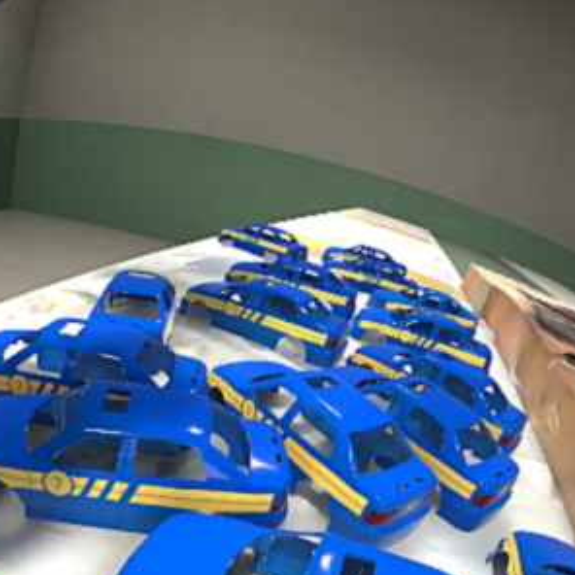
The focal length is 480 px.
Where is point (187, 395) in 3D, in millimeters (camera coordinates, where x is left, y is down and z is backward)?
(37, 39, -169)

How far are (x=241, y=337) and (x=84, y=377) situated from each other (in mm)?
133

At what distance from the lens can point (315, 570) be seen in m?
0.102

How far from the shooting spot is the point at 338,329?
33.2 centimetres

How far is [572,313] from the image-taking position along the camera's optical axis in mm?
516

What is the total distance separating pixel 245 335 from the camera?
1.123 feet

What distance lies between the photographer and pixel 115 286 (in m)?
0.273

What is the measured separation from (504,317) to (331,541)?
19.73 inches

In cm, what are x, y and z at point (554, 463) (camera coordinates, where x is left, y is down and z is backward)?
(-18.1, 10.5, -26.7)

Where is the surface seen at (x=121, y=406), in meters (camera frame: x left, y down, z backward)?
(0.067, 0.046, -0.179)

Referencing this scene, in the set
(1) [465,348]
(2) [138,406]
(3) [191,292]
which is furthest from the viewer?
(1) [465,348]

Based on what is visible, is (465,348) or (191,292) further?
(465,348)

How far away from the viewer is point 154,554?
0.112 m

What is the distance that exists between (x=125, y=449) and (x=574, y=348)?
426 mm

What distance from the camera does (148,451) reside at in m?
0.188

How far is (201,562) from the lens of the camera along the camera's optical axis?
11.1 centimetres

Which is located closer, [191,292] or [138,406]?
[138,406]

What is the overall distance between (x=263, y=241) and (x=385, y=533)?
506mm

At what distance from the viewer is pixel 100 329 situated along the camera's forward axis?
0.676 feet

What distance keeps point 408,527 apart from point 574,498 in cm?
13.3

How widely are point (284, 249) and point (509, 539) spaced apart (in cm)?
49.0

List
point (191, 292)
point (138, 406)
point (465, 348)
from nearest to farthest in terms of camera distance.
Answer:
point (138, 406) → point (191, 292) → point (465, 348)
